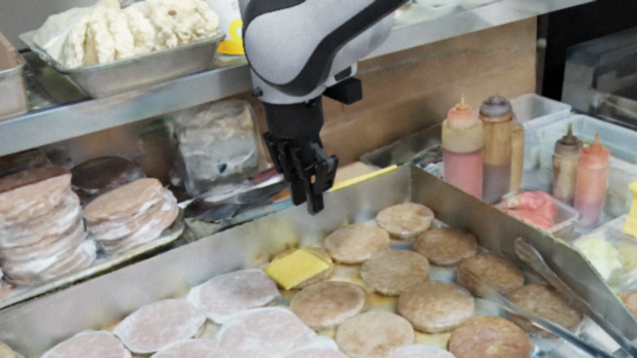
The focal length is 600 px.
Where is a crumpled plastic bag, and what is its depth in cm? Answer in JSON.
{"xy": [218, 157], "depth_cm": 104.9}
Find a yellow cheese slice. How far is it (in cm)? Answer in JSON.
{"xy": [301, 259], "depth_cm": 90.6}
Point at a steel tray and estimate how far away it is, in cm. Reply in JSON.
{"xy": [106, 261], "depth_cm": 78.1}
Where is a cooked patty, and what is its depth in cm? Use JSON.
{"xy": [492, 338], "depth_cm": 73.4}
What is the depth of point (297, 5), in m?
0.532
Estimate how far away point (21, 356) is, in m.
0.722
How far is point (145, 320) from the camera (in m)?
0.810
